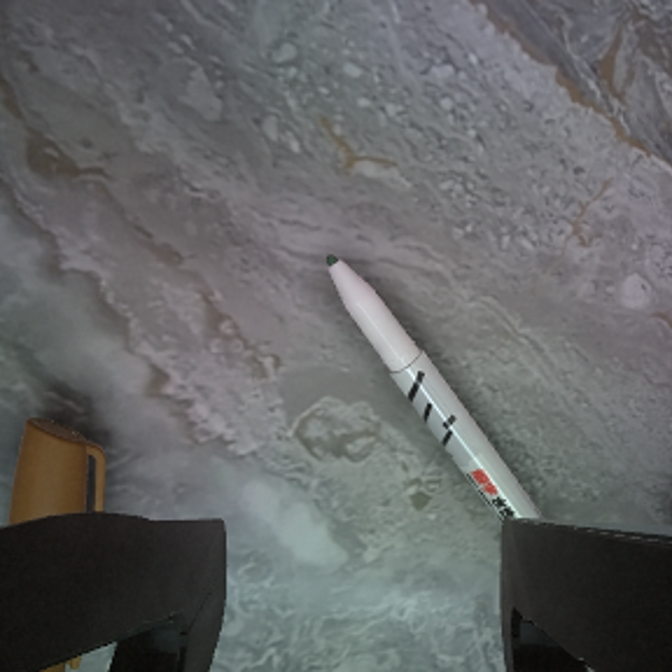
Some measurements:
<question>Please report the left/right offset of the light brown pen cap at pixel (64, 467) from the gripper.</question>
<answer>Roughly 6.3 centimeters to the left.</answer>
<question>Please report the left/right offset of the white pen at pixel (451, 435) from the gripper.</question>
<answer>Roughly 1.6 centimeters to the right.</answer>
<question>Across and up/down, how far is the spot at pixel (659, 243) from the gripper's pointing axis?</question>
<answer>Go 7.8 centimeters to the right and 4.9 centimeters up.</answer>
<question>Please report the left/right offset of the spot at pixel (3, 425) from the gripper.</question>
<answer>Roughly 8.0 centimeters to the left.</answer>
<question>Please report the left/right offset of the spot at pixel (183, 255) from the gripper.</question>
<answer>Roughly 4.5 centimeters to the left.</answer>
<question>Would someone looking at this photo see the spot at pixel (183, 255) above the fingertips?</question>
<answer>Yes.</answer>
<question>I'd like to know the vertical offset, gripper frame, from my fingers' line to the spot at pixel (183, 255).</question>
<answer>The spot at pixel (183, 255) is 4.3 centimeters up.</answer>
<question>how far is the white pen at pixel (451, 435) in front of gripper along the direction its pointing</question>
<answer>Around 7.1 centimeters to go.</answer>
